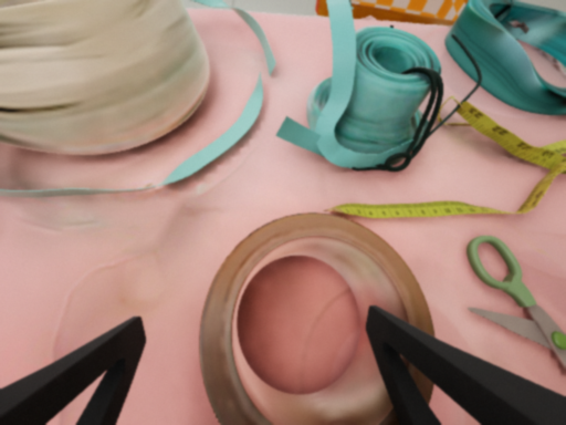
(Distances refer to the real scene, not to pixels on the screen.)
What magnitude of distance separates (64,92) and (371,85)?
186mm

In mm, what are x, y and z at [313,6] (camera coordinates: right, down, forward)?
(114, -775, 866)

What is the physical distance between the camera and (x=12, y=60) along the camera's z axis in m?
0.120

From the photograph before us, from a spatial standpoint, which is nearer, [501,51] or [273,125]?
[273,125]

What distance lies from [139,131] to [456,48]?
34.8 centimetres

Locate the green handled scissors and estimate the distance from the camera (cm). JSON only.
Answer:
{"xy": [544, 331], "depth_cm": 14.8}

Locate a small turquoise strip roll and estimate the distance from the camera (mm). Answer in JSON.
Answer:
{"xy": [390, 110], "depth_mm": 170}

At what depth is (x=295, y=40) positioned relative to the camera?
0.867ft

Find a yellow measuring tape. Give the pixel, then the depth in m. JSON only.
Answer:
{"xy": [440, 208], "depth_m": 0.183}

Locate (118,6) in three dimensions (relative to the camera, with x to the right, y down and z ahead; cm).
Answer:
(-9.3, -11.7, 13.0)

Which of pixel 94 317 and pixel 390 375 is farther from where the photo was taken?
pixel 94 317

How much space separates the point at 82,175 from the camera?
0.565ft

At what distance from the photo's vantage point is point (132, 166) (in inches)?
7.04

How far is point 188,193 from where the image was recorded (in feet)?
0.569

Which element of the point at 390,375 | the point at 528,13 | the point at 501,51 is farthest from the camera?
the point at 528,13

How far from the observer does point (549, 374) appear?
0.143 metres

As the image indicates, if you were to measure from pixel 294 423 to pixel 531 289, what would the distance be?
19.0 cm

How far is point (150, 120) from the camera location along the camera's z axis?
163 mm

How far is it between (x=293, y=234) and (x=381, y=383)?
0.254ft

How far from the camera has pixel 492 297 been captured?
6.30 inches
